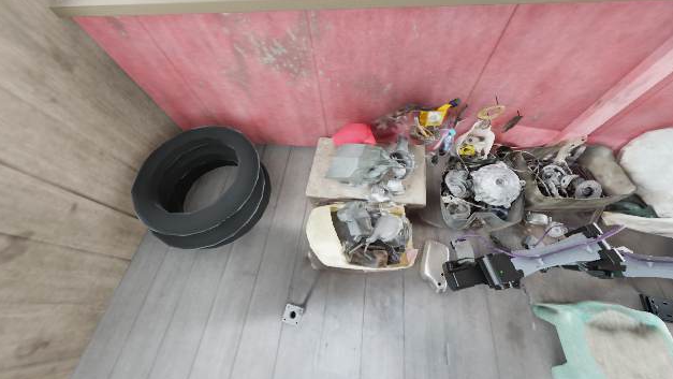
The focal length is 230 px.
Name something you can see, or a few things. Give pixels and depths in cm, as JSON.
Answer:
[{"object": "orange container", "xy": [434, 116], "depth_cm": 95.5}, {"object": "crumpled grey-green casing", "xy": [374, 159], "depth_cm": 94.3}, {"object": "round silver metal housing", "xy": [505, 180], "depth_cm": 94.4}, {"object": "metal engine cover", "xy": [434, 264], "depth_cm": 93.2}]

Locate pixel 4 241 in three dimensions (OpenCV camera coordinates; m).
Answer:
(-1.027, 0.161, 0.703)

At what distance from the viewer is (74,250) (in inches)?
34.44

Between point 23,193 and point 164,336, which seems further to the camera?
point 164,336

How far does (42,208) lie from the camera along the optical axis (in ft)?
2.557

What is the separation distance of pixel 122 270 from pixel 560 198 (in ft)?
6.308

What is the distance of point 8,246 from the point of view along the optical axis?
2.330 feet

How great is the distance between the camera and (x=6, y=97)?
27.04 inches

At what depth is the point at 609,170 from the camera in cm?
96.4

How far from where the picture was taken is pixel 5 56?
679 mm

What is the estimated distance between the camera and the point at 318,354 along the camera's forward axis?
2.808 feet

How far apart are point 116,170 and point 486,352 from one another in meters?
1.670

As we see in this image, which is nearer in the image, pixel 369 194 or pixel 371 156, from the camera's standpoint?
pixel 371 156

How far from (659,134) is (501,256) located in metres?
0.995

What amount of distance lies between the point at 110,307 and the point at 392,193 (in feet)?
4.412

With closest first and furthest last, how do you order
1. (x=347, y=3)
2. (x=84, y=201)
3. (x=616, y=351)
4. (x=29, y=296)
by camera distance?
(x=347, y=3) → (x=616, y=351) → (x=29, y=296) → (x=84, y=201)

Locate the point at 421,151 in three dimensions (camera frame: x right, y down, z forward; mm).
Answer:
(415, -182, 1098)

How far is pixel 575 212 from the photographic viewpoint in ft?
3.349
